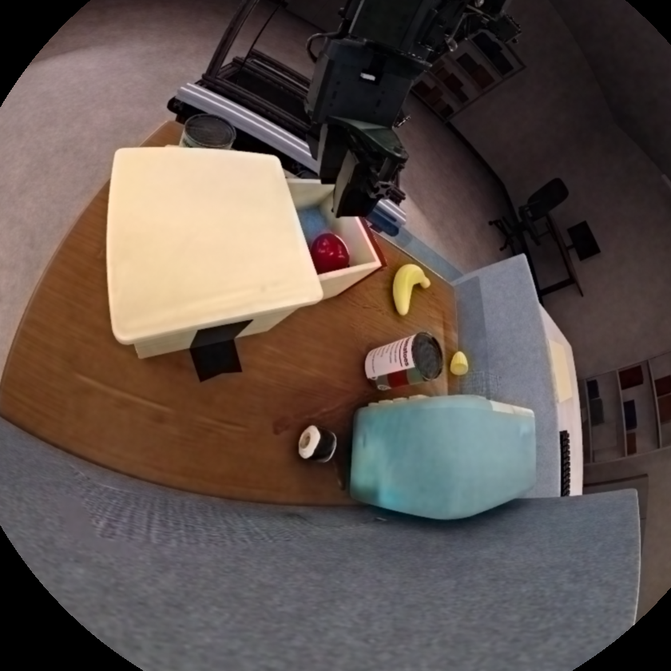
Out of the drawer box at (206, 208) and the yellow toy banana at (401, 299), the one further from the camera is the yellow toy banana.
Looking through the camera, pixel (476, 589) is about 78 millimetres away.
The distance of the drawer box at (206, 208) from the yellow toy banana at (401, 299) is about 297 millimetres.
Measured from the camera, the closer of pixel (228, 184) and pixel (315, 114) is pixel (315, 114).
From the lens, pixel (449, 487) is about 190 millimetres away.
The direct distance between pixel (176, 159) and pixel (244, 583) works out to 261 millimetres.
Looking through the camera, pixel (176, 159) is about 166 millimetres away.
